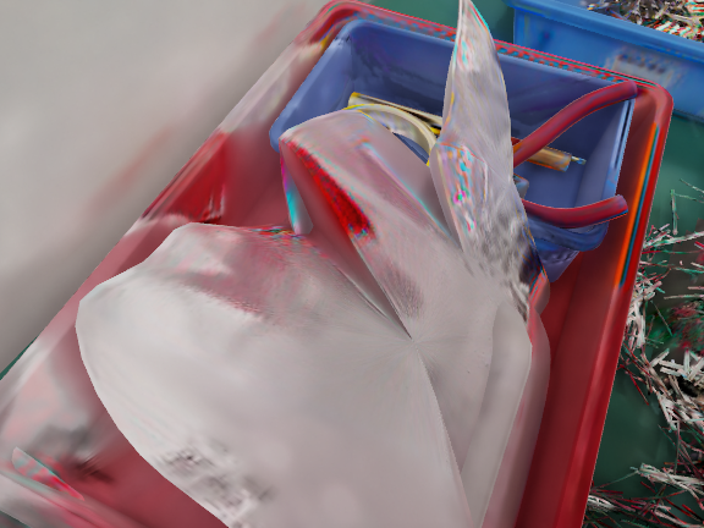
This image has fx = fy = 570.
[request] please estimate depth for the red handled pliers located at (584, 105)
I need it in millimeters.
[reply] Around 347 millimetres.
[request] Could you tell me how far apart the red handled pliers located at (584, 105) and the spot at pixel (50, 435) really are, in millimeters?
[reply] ~346 millimetres
[request] Please tell me the depth of the translucent plastic bag located at (358, 381) as seen from the camera. I need it in millimeters.
[reply] 207 millimetres, roughly.
[request] How far is the spot at pixel (262, 191) from where the picture was taken, in millimeters?
[reply] Somewhere near 382 millimetres.
[request] How far away does the spot at pixel (50, 435) sit from the point where this was shot, in millimeters?
[reply] It's about 270 millimetres away.
